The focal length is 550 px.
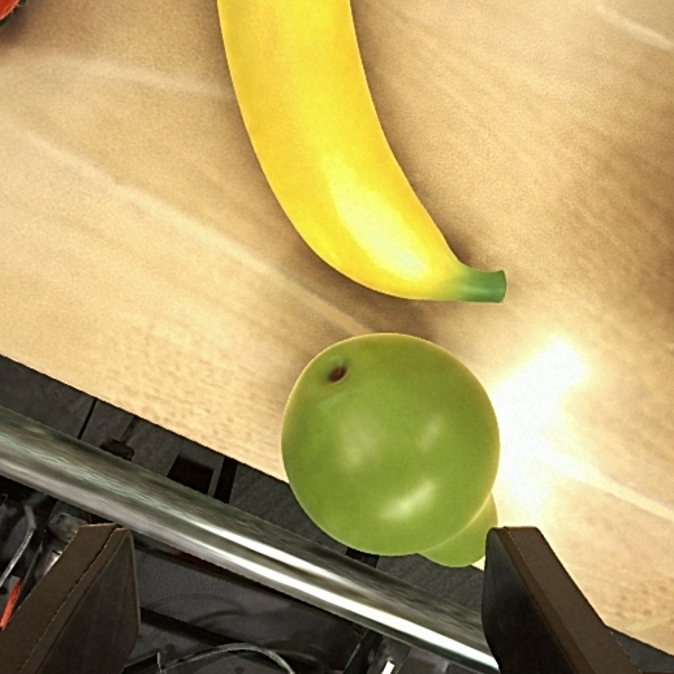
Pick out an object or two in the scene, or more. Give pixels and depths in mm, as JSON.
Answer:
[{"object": "yellow banana", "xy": [318, 186], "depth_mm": 147}]

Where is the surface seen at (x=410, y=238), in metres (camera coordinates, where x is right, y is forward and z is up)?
(0.020, 0.155, 0.027)

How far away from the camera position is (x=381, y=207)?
0.150 metres

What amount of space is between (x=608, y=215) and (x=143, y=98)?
0.508 feet

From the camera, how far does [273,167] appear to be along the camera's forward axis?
150mm

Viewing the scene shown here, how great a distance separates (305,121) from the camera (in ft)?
0.459

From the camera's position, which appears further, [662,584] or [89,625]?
[662,584]

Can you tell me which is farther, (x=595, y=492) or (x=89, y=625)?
(x=595, y=492)

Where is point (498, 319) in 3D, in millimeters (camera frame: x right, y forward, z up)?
(56, 196, 6)

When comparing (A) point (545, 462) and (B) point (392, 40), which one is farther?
(A) point (545, 462)

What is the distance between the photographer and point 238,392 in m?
0.198

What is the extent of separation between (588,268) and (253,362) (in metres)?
0.120

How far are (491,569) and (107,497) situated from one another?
18.5cm

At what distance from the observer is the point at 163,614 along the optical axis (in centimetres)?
39.8

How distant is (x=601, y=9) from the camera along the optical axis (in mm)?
170

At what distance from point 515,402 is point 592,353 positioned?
32mm

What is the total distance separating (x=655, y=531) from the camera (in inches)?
8.91

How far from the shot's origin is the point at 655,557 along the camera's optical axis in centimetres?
23.0
